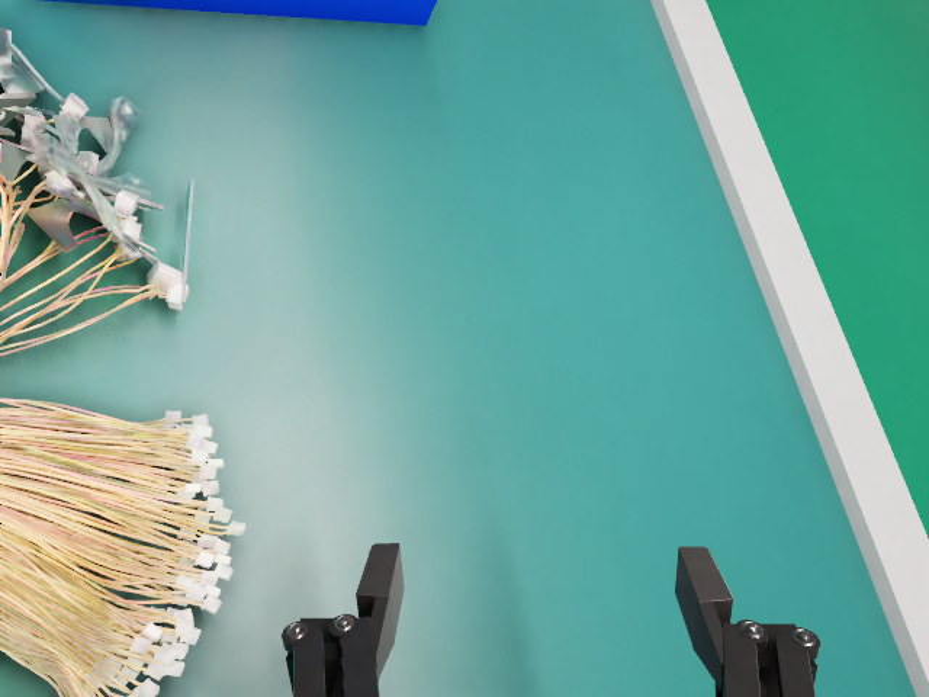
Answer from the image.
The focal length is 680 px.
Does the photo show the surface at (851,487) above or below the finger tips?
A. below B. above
B

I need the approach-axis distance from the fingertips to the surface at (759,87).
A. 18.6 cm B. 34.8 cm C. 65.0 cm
B

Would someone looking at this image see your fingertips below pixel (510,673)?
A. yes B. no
B

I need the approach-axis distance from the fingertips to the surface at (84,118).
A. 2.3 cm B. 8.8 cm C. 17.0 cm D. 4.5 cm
B

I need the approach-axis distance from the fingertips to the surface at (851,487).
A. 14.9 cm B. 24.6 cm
A

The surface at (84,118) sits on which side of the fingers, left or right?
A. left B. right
A

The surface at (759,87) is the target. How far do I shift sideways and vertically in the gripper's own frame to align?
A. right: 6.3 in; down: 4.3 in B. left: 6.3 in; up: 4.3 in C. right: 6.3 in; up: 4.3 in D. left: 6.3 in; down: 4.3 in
C

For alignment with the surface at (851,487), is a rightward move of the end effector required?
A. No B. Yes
B

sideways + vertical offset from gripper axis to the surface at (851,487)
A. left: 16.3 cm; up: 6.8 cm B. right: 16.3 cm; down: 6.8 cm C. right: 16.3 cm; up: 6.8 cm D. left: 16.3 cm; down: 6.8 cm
B

